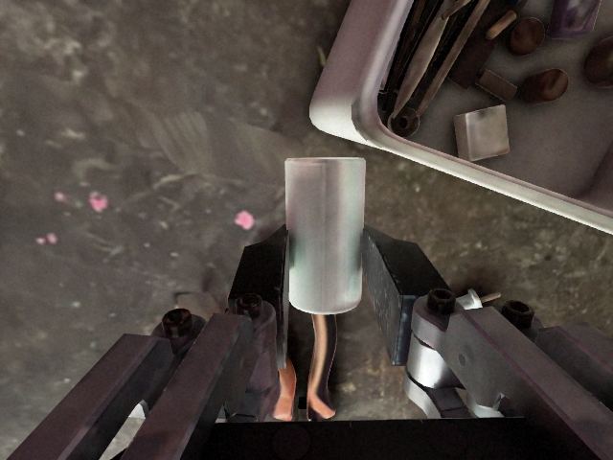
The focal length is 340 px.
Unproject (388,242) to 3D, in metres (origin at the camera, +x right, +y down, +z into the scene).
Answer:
(0.024, 0.004, 0.099)

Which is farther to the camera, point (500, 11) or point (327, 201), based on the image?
point (500, 11)

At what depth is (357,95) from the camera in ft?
0.489

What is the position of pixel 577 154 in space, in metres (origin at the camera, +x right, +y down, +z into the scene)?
(0.185, -0.051, 0.232)

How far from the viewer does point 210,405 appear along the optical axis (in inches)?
1.65

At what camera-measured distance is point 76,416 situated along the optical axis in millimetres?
39

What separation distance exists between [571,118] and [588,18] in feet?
0.190

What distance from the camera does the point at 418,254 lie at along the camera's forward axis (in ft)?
0.300

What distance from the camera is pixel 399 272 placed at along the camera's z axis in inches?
3.26

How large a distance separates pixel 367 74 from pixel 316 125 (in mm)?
89

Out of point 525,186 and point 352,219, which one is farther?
point 525,186

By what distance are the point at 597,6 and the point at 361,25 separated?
0.138 meters

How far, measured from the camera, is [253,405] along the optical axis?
6.7 cm

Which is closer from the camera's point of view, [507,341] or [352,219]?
[507,341]

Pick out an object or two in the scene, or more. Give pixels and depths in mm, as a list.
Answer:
- long thin utensil [468,25]: 204 mm
- silvery-white cylinder [324,264]: 111 mm
- pliers [320,364]: 262 mm
- dark reddish-brown oval block [554,88]: 205 mm
- dark brown disc [518,45]: 211 mm
- short tan-brown rod [501,27]: 208 mm

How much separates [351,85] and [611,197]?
182mm

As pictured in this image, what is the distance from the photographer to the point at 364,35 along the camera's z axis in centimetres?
17.8

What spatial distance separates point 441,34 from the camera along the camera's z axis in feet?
0.663
